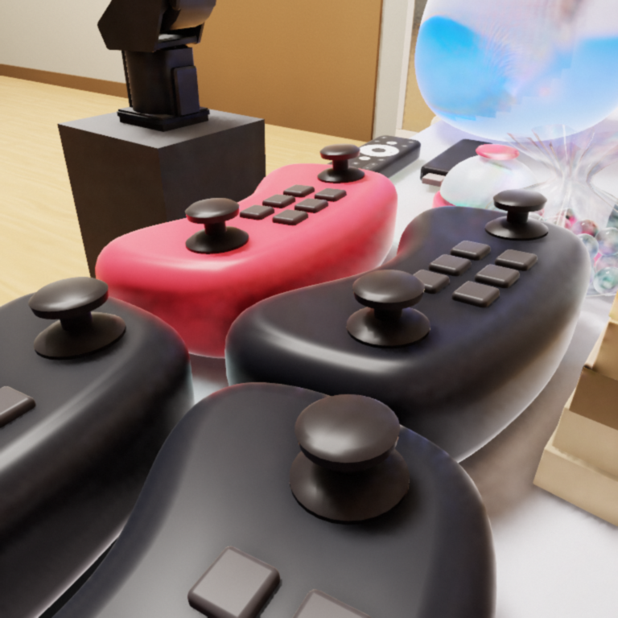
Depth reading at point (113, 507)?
128 millimetres
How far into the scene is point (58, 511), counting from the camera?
112 millimetres
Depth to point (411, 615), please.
83 millimetres
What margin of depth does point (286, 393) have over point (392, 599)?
51 millimetres
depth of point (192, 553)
96 millimetres
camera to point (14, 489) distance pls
105 millimetres
